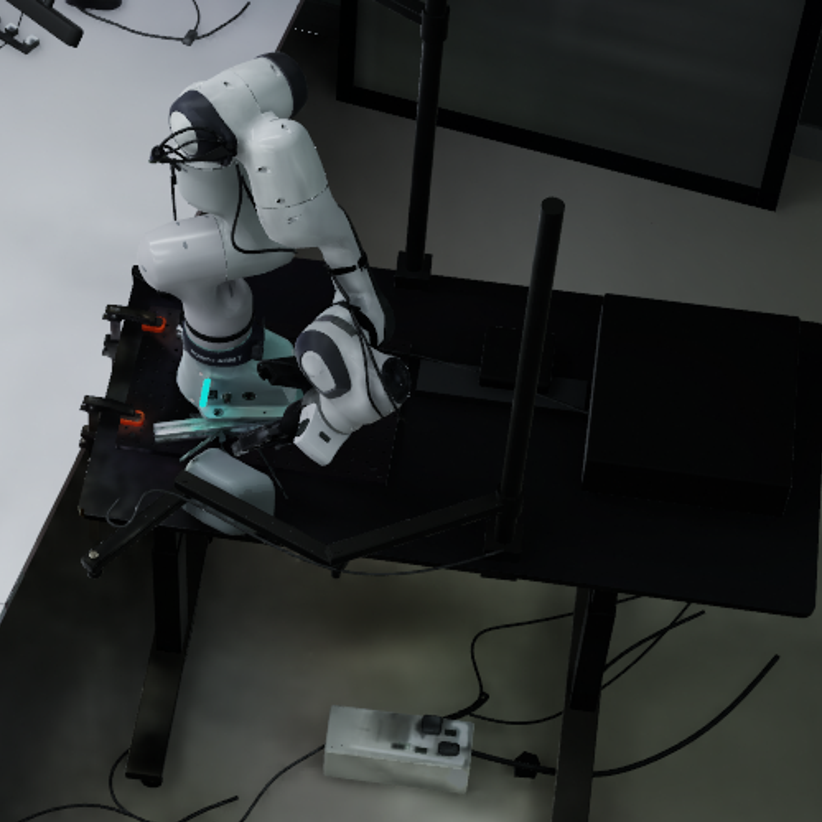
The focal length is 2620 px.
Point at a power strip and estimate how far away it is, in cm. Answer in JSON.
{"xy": [359, 732], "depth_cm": 497.5}
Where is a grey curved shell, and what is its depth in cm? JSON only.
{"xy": [244, 475], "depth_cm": 421.1}
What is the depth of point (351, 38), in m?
5.905
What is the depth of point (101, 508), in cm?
431.0
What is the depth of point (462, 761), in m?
4.934
